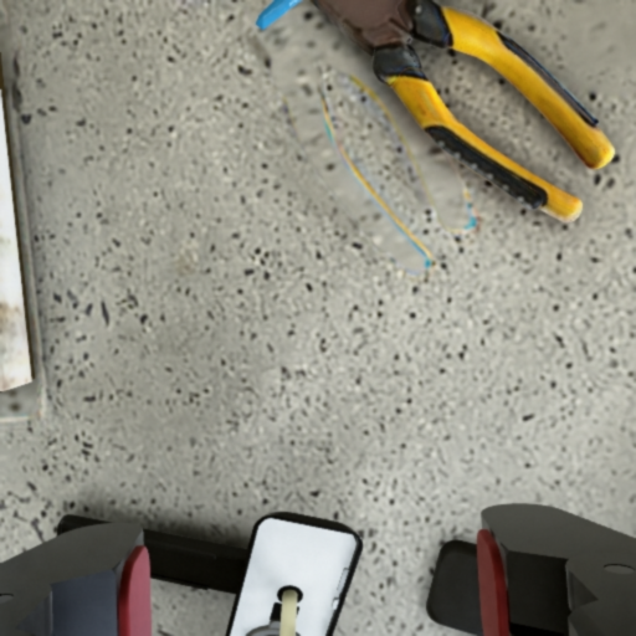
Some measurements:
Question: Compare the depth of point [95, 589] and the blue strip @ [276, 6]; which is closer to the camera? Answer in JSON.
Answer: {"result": "point [95, 589]"}

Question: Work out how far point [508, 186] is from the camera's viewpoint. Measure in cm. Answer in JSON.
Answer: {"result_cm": 26.0}

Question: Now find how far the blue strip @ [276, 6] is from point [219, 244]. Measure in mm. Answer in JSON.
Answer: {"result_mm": 108}

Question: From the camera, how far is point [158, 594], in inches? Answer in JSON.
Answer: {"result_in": 11.4}

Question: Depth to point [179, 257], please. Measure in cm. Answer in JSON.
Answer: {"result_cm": 28.0}

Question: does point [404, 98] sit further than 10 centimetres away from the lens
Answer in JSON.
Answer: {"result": true}

